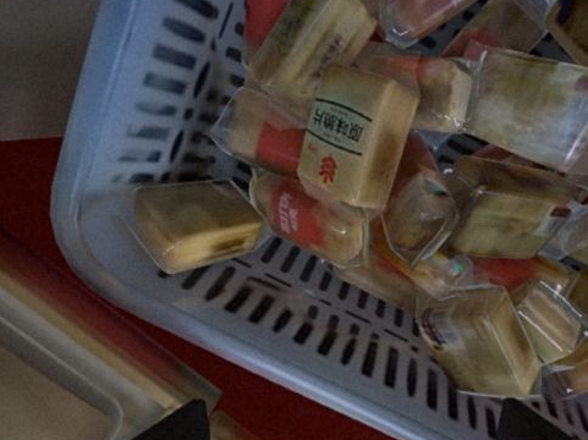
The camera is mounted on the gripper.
What does the arm have to do, in the gripper's frame, to bring its fingertips to the wrapped yellow snack at column 286, row 100?
Options: right 4.1 cm, down 7.0 cm and forward 16.5 cm | left 4.1 cm, down 7.0 cm and forward 16.5 cm | right 4.1 cm, up 7.0 cm and forward 16.5 cm | left 4.1 cm, up 7.0 cm and forward 16.5 cm
-> left 4.1 cm, up 7.0 cm and forward 16.5 cm
What's the forward offset of the wrapped snack at column 353, row 141 from the fingertips along the tool axis?
Options: 22.6 cm | 13.7 cm | 37.3 cm
-> 13.7 cm
What translation of the gripper, in its own frame, lands the fingertips on the surface at column 95, row 174?
Options: right 13.4 cm, down 3.7 cm and forward 12.5 cm | right 13.4 cm, up 3.7 cm and forward 12.5 cm | left 13.4 cm, down 3.7 cm and forward 12.5 cm | left 13.4 cm, up 3.7 cm and forward 12.5 cm
-> left 13.4 cm, up 3.7 cm and forward 12.5 cm
Say how far the tool tip is from the surface at column 463, row 232.
Options: 2.1 cm | 15.7 cm | 8.0 cm | 4.1 cm
-> 15.7 cm
L/R offset to the surface at column 141, row 282 from the tips?
Options: right 12.1 cm | left 12.1 cm
-> left 12.1 cm
Along the approach vector, what's the offset from the TCP to the surface at column 141, row 282?
Options: 12.0 cm | 24.1 cm
-> 12.0 cm
